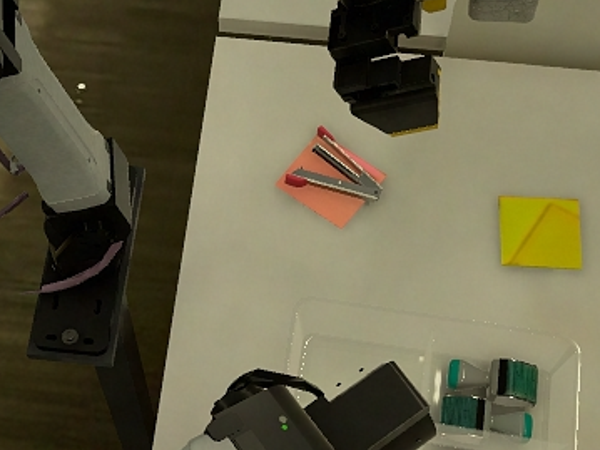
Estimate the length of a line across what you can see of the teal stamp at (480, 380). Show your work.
Real span ≈ 8.2 cm
Edge pixels: (446, 378), (537, 384)
Span in pixels = sqrt((537 - 446)^2 + (384 - 378)^2) = 91 px
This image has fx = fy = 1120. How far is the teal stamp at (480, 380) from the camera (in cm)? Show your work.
Depth = focal length * real span / span in pixels = 1120 * 8.2 / 91 = 100.9 cm
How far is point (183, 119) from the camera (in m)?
2.168
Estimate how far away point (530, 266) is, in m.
1.073
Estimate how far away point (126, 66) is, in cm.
222.6
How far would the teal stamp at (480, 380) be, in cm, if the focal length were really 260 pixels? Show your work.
Depth = focal length * real span / span in pixels = 260 * 8.2 / 91 = 23.4 cm
